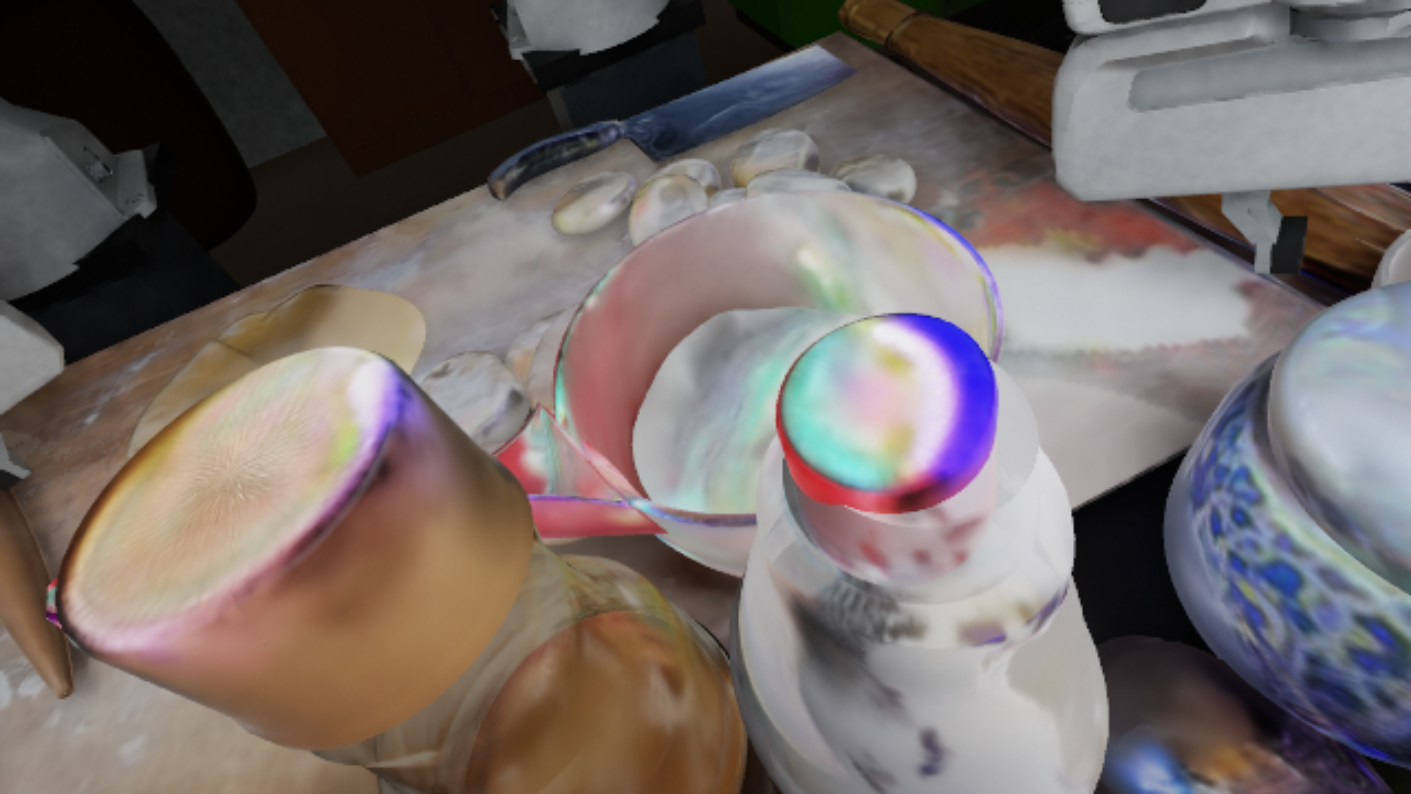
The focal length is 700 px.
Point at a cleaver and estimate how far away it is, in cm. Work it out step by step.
Position in the image: (803, 78)
Opposite edges: (489, 188), (848, 65)
Size in pixels = √((848 − 489)² + (188 − 65)²) = 379 px
Real size ≈ 29.3 cm
Distance from the camera = focal length × real size / size in pixels = 700 × 29.3 / 379 = 54.1 cm
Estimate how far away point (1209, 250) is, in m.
0.354
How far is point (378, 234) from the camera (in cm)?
54.7
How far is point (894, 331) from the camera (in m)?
0.095
